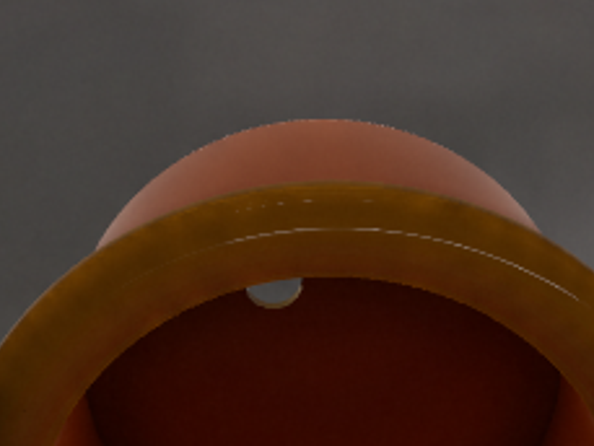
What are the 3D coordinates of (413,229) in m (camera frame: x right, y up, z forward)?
(0.007, 0.000, 0.107)

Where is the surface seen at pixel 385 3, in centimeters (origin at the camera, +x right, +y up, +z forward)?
(1.0, 2.5, 20.1)

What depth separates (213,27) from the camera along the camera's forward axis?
0.20m

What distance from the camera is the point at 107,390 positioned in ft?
0.47

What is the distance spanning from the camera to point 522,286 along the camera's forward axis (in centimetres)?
10.8

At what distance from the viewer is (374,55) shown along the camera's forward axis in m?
0.20

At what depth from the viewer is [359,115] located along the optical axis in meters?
0.21

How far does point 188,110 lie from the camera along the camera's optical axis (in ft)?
0.67

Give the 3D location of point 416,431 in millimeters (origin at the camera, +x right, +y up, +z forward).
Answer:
(10, -17, 145)

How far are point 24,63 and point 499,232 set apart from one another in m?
0.11

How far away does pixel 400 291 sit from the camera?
14.0 cm

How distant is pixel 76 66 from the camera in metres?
0.20

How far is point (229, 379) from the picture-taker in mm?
143
